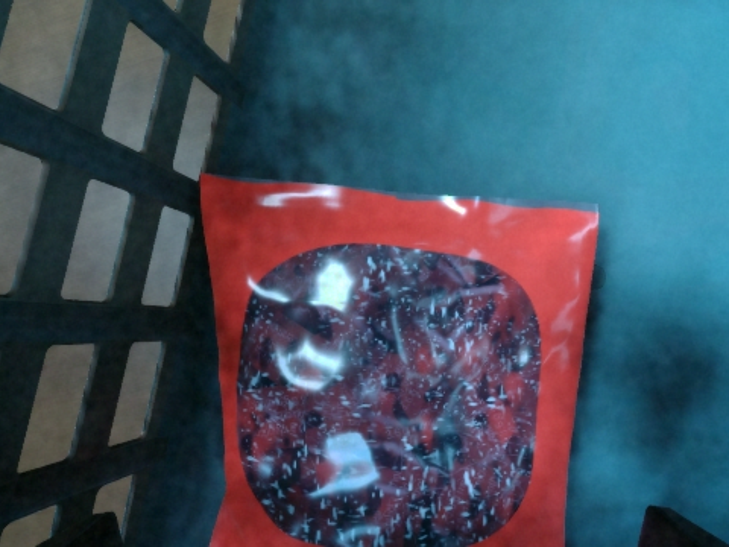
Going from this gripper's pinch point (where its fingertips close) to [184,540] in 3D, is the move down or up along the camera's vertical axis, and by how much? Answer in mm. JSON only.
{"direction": "down", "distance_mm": 29}

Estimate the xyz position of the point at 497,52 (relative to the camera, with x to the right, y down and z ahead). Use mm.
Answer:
(43, -72, 151)

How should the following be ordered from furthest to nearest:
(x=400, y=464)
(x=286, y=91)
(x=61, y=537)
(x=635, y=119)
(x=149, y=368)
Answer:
(x=149, y=368) → (x=286, y=91) → (x=635, y=119) → (x=400, y=464) → (x=61, y=537)

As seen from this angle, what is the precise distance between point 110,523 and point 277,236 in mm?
69

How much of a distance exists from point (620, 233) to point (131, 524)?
162mm

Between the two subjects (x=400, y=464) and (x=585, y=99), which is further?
(x=585, y=99)

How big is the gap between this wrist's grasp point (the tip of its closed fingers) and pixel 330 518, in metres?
0.025

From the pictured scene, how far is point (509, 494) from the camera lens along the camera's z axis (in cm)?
11.6

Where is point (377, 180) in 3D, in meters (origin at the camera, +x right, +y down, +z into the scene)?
(0.005, -0.030, 0.154)

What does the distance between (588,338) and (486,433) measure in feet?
0.146

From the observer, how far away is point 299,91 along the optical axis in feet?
0.535

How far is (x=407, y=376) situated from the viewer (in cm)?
11.5

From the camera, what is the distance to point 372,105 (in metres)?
0.157

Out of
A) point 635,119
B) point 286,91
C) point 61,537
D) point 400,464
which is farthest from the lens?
point 286,91

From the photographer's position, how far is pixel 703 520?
12.5 cm

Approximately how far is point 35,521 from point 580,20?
0.878 ft

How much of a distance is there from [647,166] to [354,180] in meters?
0.091

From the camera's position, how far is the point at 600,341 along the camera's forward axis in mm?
135

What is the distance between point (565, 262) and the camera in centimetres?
11.9

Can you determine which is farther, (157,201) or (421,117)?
(421,117)

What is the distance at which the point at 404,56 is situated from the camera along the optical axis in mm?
157

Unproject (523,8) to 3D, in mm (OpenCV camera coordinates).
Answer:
(52, -86, 150)

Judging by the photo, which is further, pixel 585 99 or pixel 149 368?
pixel 149 368

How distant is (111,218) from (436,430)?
0.159 meters

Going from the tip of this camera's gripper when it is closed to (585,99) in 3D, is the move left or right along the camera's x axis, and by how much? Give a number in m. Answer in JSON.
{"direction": "right", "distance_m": 0.065}

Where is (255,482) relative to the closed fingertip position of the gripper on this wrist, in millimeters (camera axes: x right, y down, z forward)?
(-31, -2, 25)

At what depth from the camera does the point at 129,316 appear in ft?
0.398
